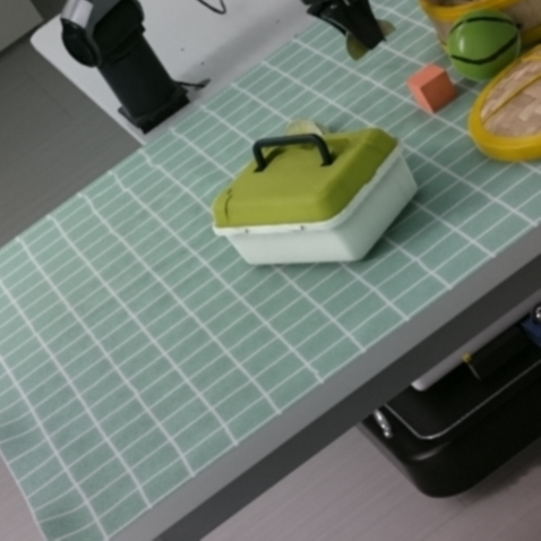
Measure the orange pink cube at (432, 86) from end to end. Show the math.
True size ~ 4.7 cm
Edge pixels: (420, 70), (445, 105)
Apparent size = sqrt((445 - 420)**2 + (105 - 70)**2) = 43 px
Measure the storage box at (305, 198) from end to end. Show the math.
True size ~ 20.4 cm
Edge pixels: (211, 207), (416, 189)
Apparent size = sqrt((416 - 211)**2 + (207 - 189)**2) = 206 px
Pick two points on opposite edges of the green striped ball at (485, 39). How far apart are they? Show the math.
True size ~ 7.6 cm
Edge pixels: (466, 77), (500, 11)
Apparent size = sqrt((500 - 466)**2 + (77 - 11)**2) = 74 px
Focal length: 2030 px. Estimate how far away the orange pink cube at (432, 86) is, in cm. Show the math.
Distance = focal length * true size / apparent size = 2030 * 4.7 / 43 = 221.9 cm
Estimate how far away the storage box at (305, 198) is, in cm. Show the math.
Distance = focal length * true size / apparent size = 2030 * 20.4 / 206 = 201.0 cm
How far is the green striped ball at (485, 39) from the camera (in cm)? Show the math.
Distance = focal length * true size / apparent size = 2030 * 7.6 / 74 = 208.5 cm
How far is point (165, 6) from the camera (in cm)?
290.9
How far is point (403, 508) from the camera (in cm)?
294.8
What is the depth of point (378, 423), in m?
2.95
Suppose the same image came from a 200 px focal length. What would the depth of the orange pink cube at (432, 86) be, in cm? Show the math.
Distance = focal length * true size / apparent size = 200 * 4.7 / 43 = 21.9 cm
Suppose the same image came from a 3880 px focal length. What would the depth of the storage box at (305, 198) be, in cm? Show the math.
Distance = focal length * true size / apparent size = 3880 * 20.4 / 206 = 384.2 cm
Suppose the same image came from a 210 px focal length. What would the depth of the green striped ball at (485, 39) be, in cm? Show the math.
Distance = focal length * true size / apparent size = 210 * 7.6 / 74 = 21.6 cm
